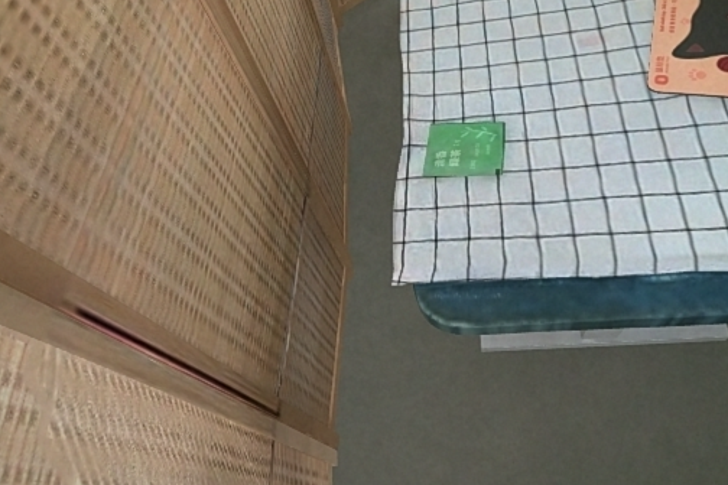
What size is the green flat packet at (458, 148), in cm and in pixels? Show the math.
Physical size ≈ 9.9 cm
Endpoints: (426, 148), (503, 148)
Size in the image = 503 - 426 = 77 px
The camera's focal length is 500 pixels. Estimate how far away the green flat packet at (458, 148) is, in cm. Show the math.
Depth = focal length · physical size / size in the image = 500 · 9.9 / 77 = 64.3 cm
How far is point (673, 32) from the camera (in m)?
0.67
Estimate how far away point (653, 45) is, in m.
0.67
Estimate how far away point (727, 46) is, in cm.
64.2
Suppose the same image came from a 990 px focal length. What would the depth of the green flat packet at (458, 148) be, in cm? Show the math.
Depth = focal length · physical size / size in the image = 990 · 9.9 / 77 = 127.3 cm
